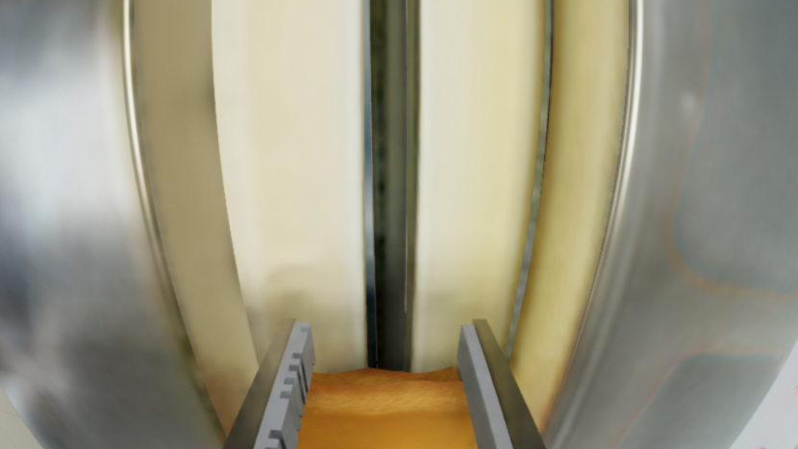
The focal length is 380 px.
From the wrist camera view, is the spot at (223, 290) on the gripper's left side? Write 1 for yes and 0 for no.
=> 1
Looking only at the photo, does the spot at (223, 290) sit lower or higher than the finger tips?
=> higher
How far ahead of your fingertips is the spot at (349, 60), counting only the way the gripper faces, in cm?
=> 2.5 cm
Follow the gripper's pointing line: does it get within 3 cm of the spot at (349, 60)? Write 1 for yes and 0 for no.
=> 0
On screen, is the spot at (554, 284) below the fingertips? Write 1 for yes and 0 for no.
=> 0
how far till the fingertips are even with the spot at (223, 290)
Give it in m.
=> 0.013 m
